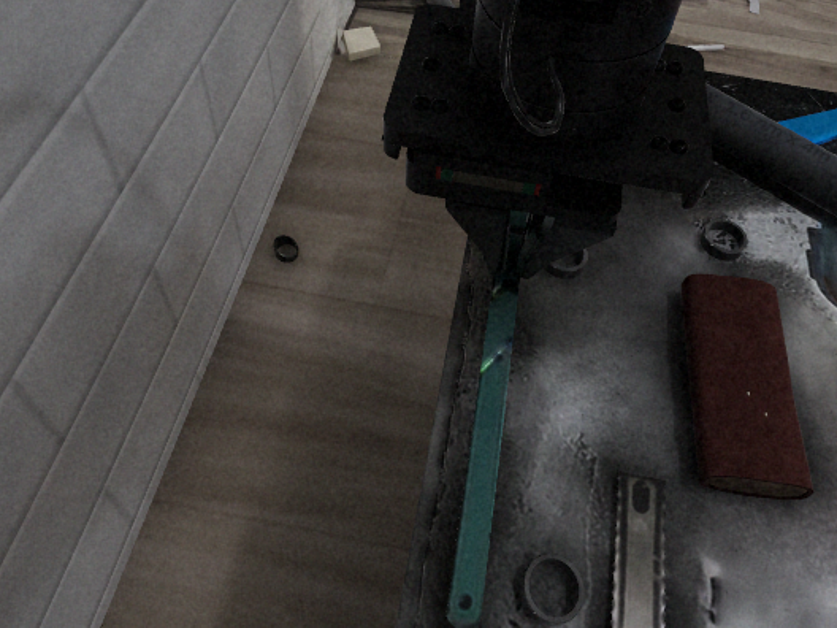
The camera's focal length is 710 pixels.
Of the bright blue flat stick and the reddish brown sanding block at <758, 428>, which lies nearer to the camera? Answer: That's the reddish brown sanding block.
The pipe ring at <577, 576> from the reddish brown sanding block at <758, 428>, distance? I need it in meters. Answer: Around 0.091 metres, point to point.
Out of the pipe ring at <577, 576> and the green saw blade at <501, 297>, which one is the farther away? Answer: That would be the green saw blade.
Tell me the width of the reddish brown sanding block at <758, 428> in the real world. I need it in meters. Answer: About 0.041 metres.
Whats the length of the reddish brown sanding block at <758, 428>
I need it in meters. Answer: around 0.095 metres
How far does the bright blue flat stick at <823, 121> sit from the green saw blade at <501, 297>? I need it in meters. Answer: Roughly 0.251 metres in a straight line.
